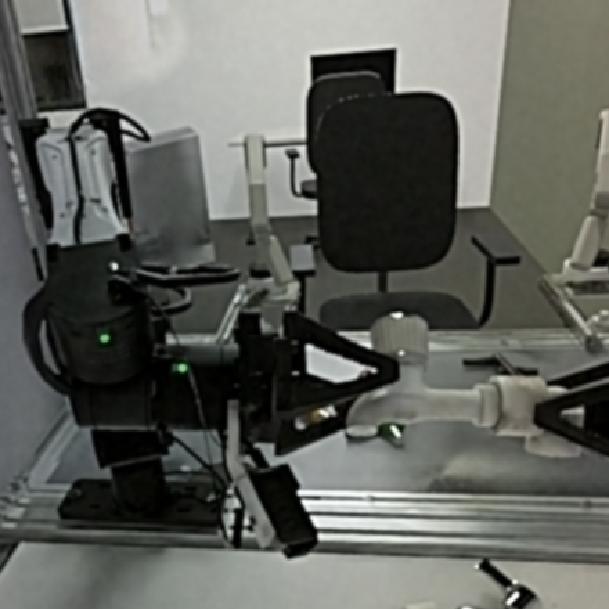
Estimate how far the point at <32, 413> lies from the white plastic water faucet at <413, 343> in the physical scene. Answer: 63.5cm
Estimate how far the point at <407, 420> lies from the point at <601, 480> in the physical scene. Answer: 49.6cm
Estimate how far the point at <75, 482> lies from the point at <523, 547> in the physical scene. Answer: 54.0cm
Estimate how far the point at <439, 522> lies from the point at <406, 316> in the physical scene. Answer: 38.1cm
